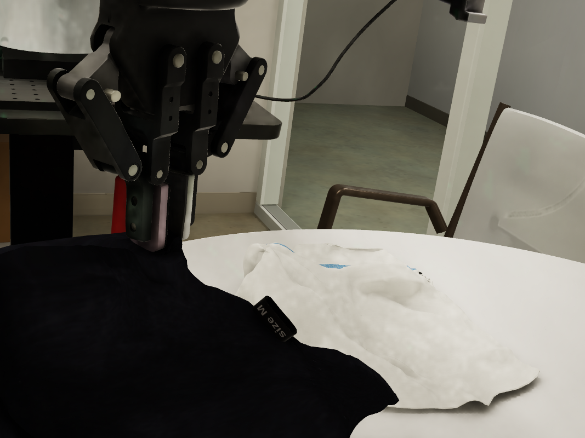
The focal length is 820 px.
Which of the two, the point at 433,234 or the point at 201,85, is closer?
the point at 201,85

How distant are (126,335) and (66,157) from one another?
2.224 feet

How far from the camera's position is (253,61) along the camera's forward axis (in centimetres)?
43.2

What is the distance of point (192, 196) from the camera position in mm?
423

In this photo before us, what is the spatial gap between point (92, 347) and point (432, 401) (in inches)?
12.71

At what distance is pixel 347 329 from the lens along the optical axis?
71.6 cm

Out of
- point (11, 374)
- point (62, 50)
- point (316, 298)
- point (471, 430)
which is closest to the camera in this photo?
point (11, 374)

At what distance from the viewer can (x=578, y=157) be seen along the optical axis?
1.415 meters

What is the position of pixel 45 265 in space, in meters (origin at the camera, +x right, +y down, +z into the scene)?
(-0.128, 0.024, 0.421)

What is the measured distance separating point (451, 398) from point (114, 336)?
1.098 ft

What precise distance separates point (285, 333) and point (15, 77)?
2.568ft

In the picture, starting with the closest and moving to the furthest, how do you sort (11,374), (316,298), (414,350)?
(11,374), (316,298), (414,350)

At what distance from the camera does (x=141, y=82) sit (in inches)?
14.55

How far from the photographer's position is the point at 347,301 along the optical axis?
752 mm

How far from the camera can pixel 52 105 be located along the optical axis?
0.970m

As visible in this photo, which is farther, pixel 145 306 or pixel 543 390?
pixel 543 390

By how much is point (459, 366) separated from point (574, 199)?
0.799 m

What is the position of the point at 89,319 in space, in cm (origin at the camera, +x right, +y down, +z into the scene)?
(-10.4, 5.2, 41.8)

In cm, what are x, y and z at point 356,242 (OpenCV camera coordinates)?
(7.6, 2.8, 97.4)

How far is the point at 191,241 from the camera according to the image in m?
0.916

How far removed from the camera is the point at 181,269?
40.5 centimetres

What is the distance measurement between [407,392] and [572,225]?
0.858 m
